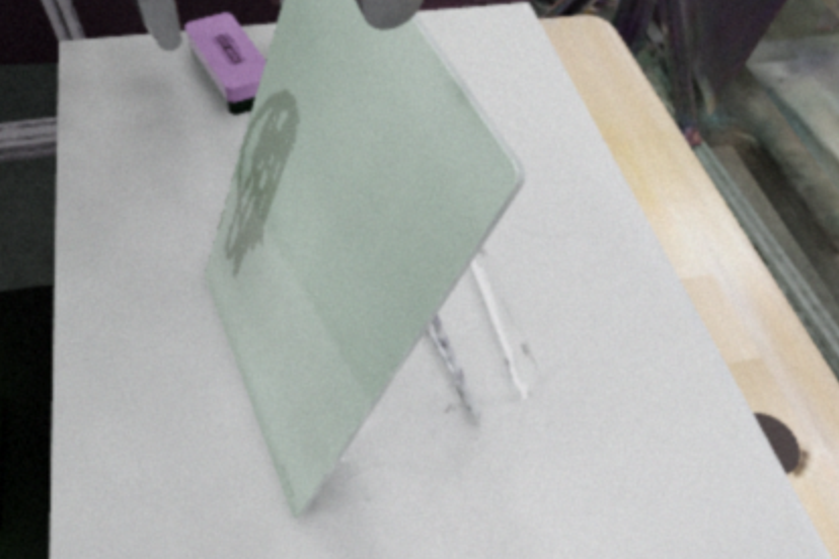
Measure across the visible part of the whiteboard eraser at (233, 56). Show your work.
True size ≈ 5.5 cm
Endpoints: (205, 76), (253, 44)
Size in pixels = √((253 - 205)² + (76 - 44)²) = 58 px
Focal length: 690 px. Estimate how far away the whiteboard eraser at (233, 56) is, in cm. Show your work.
Depth = focal length × true size / size in pixels = 690 × 5.5 / 58 = 65.4 cm
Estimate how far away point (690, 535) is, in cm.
47.8
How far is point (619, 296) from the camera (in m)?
0.581
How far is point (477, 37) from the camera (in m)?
0.750
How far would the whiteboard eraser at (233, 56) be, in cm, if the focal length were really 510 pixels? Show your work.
Depth = focal length × true size / size in pixels = 510 × 5.5 / 58 = 48.4 cm
